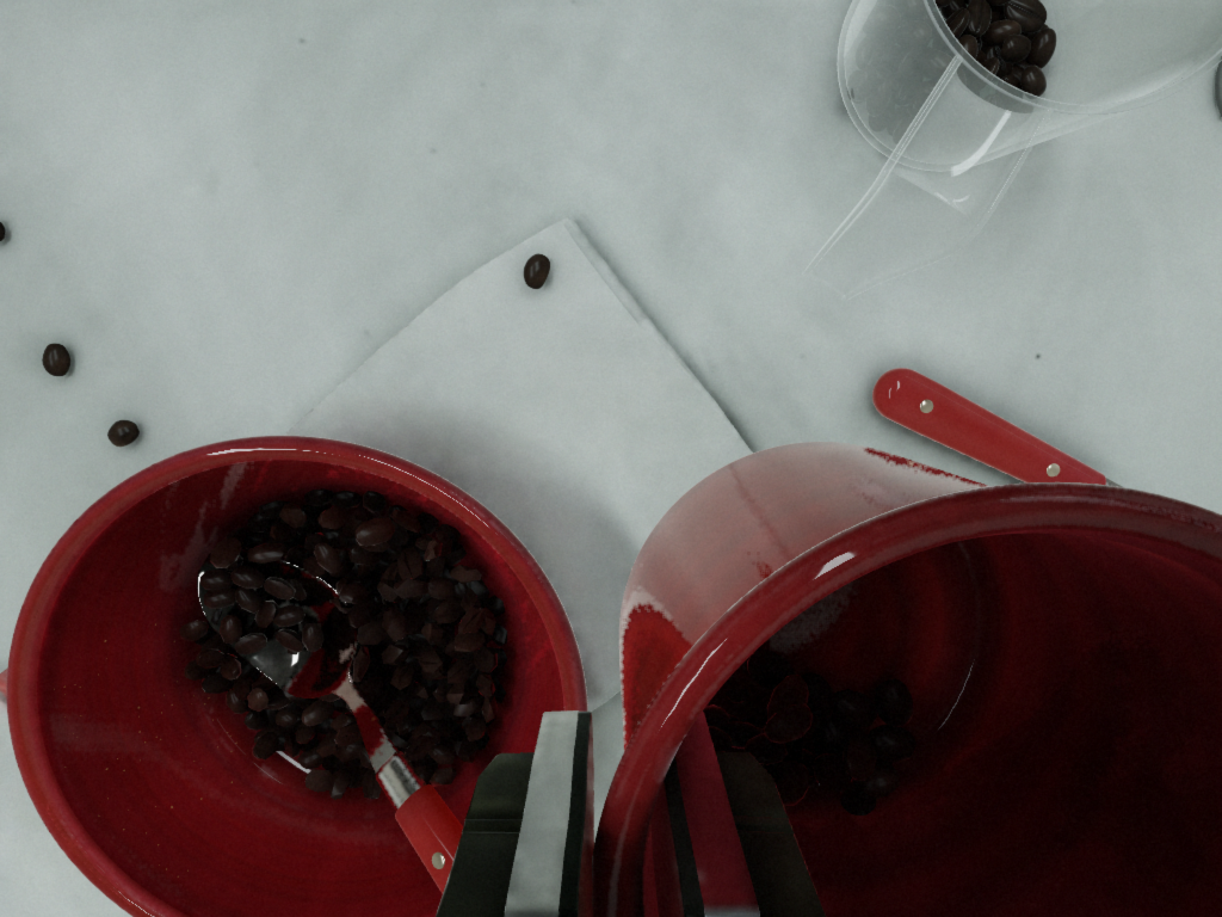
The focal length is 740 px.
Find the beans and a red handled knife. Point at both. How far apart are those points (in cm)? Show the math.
Beans: at (458, 695), depth ≈ 25.6 cm
Red handled knife: at (1025, 456), depth ≈ 25.1 cm
Offset in the image plane ≈ 21.0 cm
Depth offset = 25.6 - 25.1 = 0.5 cm
Distance = √(offset in the image plane² + depth offset²) = √(21.0² + 0.5²) = 21.0 cm
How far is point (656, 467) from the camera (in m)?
0.257
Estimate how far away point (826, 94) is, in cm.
24.3
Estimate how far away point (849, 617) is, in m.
0.156
